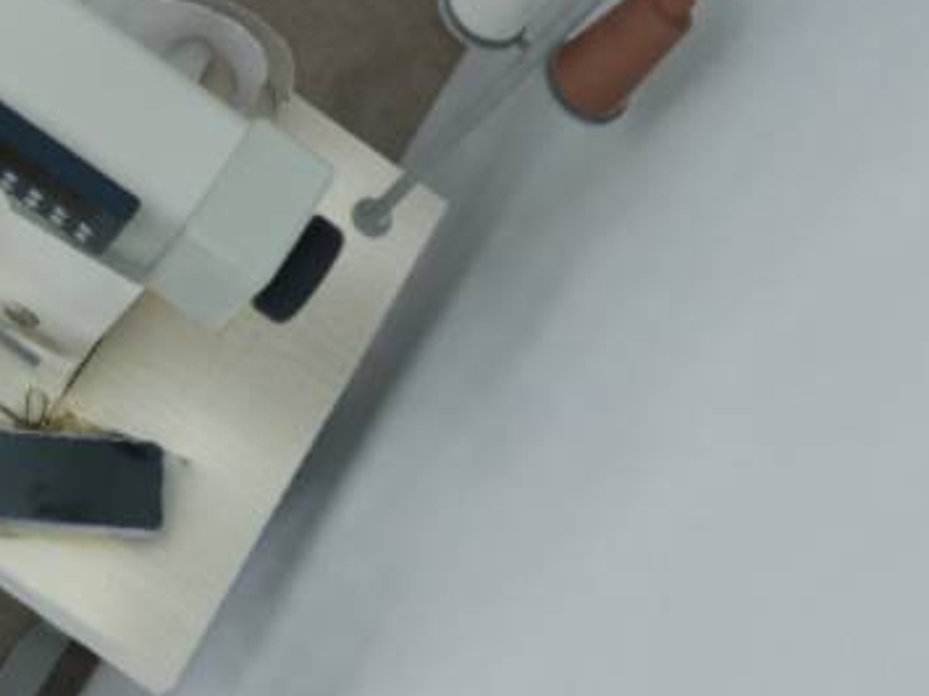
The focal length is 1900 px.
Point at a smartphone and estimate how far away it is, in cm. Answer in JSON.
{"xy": [85, 497], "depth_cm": 154.9}
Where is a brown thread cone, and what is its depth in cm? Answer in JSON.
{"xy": [644, 24], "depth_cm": 138.8}
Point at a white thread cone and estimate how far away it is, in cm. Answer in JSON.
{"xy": [505, 1], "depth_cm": 143.1}
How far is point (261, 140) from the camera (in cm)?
123.0
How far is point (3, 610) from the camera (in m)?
2.324
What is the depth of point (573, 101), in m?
1.471
